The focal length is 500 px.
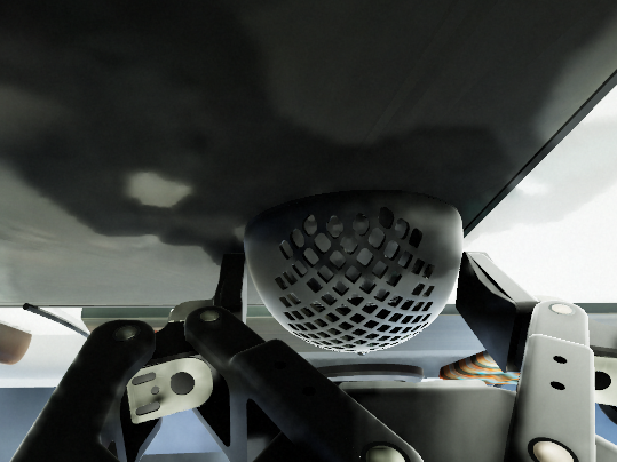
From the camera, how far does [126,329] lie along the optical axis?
11.0 centimetres

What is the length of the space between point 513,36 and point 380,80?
22 millimetres

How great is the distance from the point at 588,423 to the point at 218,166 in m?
0.09

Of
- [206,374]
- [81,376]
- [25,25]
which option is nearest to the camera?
[25,25]

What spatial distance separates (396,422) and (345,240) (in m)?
0.07

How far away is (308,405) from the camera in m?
0.08

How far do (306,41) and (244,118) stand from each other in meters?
0.02

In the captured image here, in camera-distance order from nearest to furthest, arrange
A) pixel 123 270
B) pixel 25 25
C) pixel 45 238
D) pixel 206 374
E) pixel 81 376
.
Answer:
pixel 25 25 → pixel 81 376 → pixel 206 374 → pixel 45 238 → pixel 123 270

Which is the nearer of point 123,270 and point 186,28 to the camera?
point 186,28

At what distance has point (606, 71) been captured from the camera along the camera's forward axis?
0.297 feet

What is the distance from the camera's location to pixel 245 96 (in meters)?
0.09

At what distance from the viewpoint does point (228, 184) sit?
12.2 centimetres

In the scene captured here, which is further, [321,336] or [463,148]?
[321,336]

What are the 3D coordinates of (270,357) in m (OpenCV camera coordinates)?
(-0.007, 0.024, 0.096)

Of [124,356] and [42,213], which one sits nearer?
[124,356]

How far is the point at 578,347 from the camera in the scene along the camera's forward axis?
103 mm

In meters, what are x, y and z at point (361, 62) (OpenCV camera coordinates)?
(0.009, -0.029, 0.085)

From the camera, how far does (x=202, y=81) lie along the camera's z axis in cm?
8.8

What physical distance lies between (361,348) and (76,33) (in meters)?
0.12

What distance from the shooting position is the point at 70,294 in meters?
0.20

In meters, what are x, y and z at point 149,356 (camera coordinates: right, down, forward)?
(-0.035, 0.028, 0.108)

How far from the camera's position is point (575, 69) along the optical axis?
90mm

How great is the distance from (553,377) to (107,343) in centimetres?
9.0
